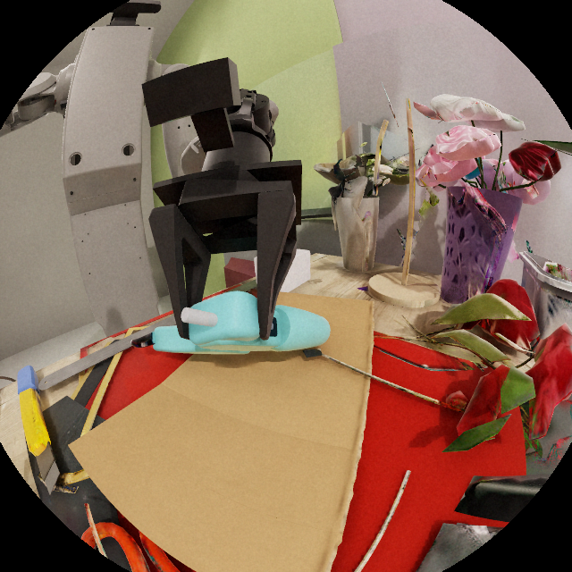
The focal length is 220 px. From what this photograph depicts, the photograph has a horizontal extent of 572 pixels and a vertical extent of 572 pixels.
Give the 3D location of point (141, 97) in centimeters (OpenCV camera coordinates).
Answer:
(-31.7, -41.3, 29.4)

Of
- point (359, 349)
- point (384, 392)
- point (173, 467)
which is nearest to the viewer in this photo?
point (173, 467)

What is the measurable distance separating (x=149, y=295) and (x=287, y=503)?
556 mm

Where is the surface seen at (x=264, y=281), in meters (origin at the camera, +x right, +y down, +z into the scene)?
(-0.011, -0.002, 0.115)

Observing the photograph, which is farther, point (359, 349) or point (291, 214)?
point (359, 349)

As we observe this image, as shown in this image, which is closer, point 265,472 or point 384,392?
point 265,472

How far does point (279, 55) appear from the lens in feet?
1.603

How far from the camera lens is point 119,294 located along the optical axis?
43.9cm

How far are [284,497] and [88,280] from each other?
55.5cm

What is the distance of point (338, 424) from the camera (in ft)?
0.417

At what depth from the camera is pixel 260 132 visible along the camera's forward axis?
0.156 m

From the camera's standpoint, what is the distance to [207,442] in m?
0.111

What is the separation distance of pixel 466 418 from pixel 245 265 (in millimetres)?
906

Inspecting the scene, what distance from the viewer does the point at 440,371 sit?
161 mm

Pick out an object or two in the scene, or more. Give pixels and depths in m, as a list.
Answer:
- red artificial roses [513, 314]: 0.120 m
- red rose [483, 400]: 0.090 m
- purple vase [493, 224]: 0.188 m
- whitish tapered vase [363, 235]: 0.397 m
- round wooden stand [389, 284]: 0.332 m
- teal glue gun [222, 326]: 0.107 m

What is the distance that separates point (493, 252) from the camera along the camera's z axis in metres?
0.202

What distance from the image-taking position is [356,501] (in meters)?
0.077
